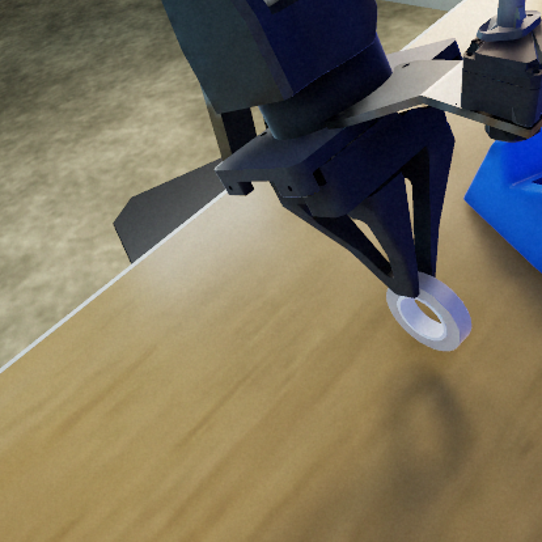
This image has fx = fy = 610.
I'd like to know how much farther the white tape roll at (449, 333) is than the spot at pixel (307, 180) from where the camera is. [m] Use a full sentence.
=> Along the optical axis, the white tape roll at (449, 333) is offset behind the spot at pixel (307, 180) by 0.078 metres.
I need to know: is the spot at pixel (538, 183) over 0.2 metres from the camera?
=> yes
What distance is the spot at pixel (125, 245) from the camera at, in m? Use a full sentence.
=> The distance between the camera and the spot at pixel (125, 245) comes out to 1.261 metres.
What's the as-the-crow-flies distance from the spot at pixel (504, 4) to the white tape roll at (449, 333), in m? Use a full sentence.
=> Taking depth into account, the spot at pixel (504, 4) and the white tape roll at (449, 333) are 0.165 metres apart.
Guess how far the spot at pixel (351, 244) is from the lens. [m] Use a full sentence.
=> In this image, the depth of the spot at pixel (351, 244) is roughly 0.292 metres.
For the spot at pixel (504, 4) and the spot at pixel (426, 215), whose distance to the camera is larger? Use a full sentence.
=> Comparing the spot at pixel (504, 4) with the spot at pixel (426, 215), the object at greater depth is the spot at pixel (426, 215).
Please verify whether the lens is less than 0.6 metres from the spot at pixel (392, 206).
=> yes
